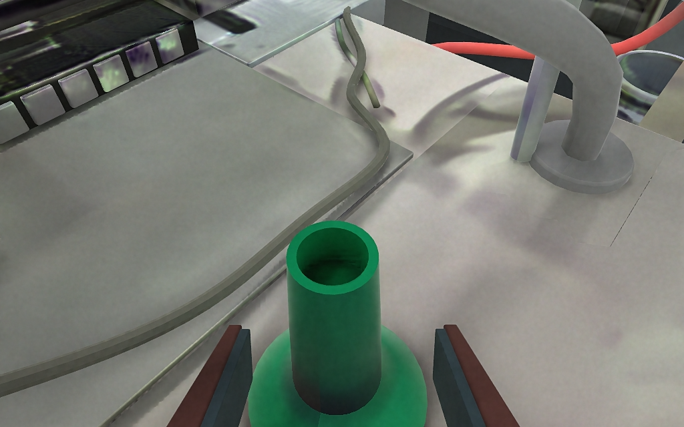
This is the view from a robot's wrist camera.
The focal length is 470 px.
Please compute the straight-line distance between the panel cable located at column 97, row 353 and point column 397, row 212. Answer: 155mm
how far away is the panel cable located at column 97, row 353 from the camera in this shot Answer: 164mm
Judging from the image, how far is point column 542, row 263 from point column 554, row 364? Answer: 53mm
